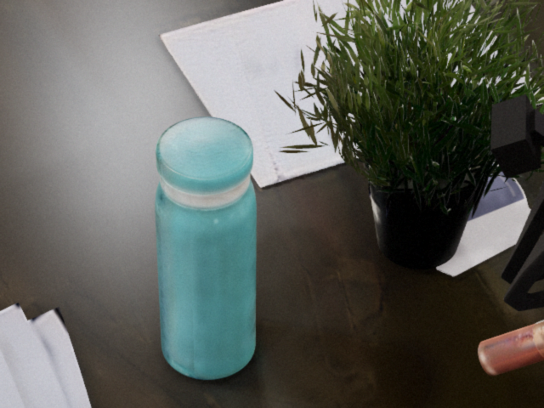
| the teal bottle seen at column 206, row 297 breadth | 7 cm. |
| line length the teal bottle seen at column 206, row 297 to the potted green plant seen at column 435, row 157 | 19 cm. |
